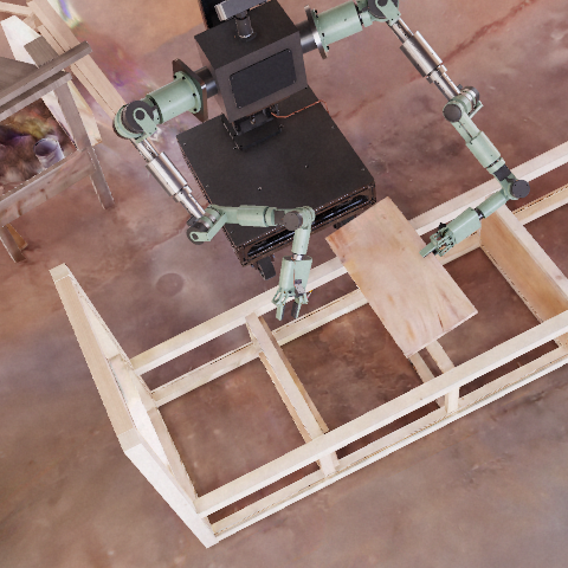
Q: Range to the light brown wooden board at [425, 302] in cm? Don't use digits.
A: two hundred sixty-two centimetres
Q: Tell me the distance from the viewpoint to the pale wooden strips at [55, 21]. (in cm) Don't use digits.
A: two hundred seventy-six centimetres
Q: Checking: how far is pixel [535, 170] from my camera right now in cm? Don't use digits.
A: two hundred ninety-four centimetres
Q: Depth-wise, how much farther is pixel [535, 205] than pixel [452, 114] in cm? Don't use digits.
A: fifty-five centimetres
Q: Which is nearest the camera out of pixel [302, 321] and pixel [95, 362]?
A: pixel [95, 362]
